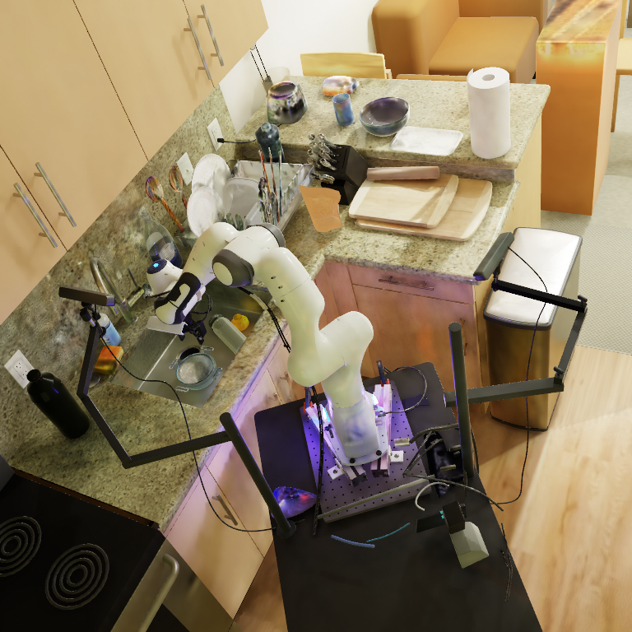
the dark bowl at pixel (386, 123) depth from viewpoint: 282 cm
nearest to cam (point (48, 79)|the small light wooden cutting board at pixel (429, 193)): point (48, 79)
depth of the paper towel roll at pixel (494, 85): 234 cm
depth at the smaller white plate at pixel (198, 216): 261 cm
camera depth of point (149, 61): 204 cm
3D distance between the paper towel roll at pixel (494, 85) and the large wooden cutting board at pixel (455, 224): 47 cm
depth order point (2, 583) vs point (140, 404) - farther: point (140, 404)
